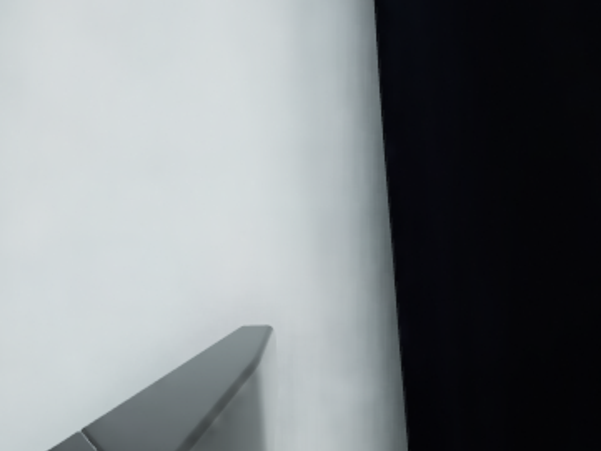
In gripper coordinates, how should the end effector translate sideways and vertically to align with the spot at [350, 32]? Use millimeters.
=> 13 millimeters left; 36 millimeters up
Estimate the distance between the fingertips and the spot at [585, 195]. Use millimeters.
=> 31 millimeters
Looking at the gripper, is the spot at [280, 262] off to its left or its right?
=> left
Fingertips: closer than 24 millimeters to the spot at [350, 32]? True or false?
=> false
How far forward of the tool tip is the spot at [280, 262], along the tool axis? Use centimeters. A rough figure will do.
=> 2 centimeters
